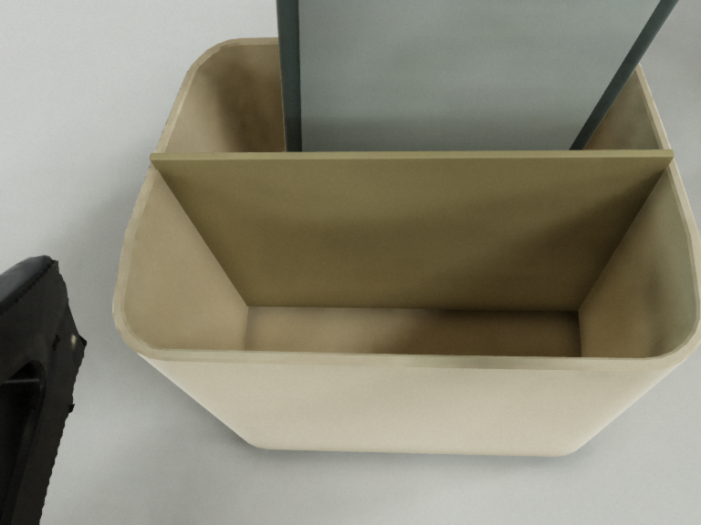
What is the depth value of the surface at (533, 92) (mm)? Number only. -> 181
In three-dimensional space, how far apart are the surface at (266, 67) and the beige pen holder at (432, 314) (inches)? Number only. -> 3.9
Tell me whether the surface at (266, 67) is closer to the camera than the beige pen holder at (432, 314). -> Yes
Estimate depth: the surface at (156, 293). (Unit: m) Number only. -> 0.182
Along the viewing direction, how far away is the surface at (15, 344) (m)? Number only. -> 0.088
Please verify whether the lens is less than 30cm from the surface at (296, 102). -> Yes
